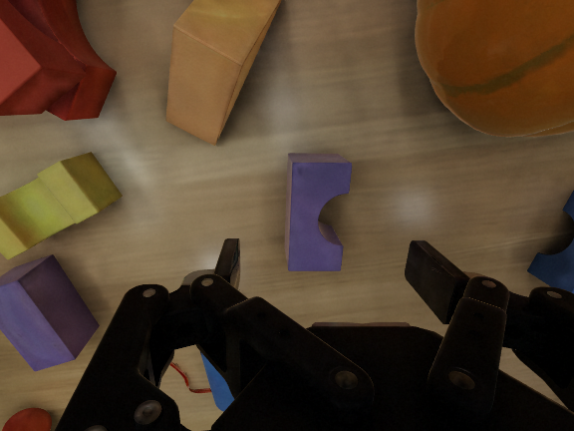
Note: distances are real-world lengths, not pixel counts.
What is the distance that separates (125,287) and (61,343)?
0.057m

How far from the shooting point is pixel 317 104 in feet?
0.697

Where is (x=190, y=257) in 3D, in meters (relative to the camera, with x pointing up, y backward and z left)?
(-0.035, -0.245, 0.079)

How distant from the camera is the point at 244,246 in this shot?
246 millimetres

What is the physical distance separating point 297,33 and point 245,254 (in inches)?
6.40

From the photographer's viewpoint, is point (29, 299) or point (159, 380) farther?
point (29, 299)

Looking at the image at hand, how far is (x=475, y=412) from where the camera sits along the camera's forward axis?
6.3 cm

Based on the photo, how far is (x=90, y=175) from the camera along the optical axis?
0.644 feet

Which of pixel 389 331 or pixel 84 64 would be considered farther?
pixel 84 64

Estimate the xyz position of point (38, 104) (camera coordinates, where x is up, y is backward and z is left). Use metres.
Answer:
(0.058, -0.152, 0.131)

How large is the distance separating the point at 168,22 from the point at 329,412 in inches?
8.66

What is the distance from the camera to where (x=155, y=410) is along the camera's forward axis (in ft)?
0.197

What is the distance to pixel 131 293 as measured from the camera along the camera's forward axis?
0.096 meters

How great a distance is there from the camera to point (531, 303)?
11.1cm

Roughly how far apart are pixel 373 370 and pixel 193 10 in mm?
174

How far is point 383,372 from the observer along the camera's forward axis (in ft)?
0.250
